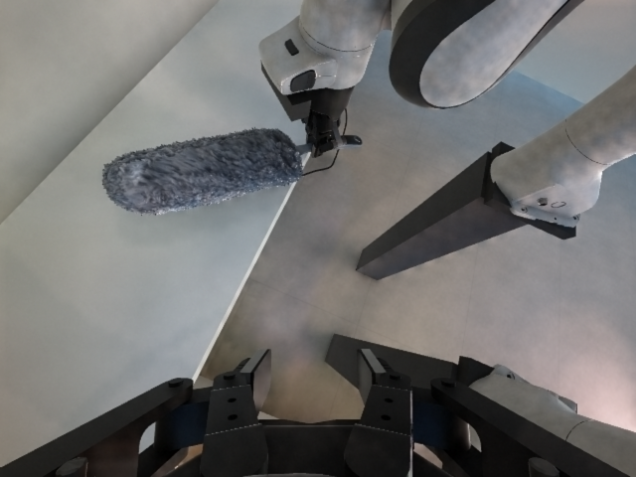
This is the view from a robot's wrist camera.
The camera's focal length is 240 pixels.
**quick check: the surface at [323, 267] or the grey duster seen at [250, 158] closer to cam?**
the grey duster seen at [250, 158]

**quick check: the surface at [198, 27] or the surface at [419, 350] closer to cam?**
the surface at [198, 27]

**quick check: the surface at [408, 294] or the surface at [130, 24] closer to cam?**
the surface at [130, 24]

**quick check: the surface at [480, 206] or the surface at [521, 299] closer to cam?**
the surface at [480, 206]

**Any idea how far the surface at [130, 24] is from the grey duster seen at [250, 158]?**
~38.7 cm

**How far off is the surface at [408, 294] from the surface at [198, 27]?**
~143.9 cm

